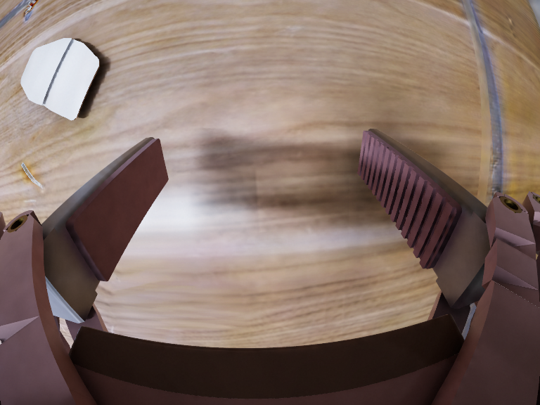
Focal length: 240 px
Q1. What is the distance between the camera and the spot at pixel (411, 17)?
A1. Approximately 10.9 centimeters.

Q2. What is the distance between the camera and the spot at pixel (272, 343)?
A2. Approximately 14.1 centimeters.

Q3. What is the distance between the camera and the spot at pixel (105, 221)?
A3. Approximately 5.1 centimeters.

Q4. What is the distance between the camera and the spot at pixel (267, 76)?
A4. Approximately 11.4 centimeters.

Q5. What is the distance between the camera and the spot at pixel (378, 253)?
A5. Approximately 13.4 centimeters.

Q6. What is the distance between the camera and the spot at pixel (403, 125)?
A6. Approximately 12.2 centimeters.

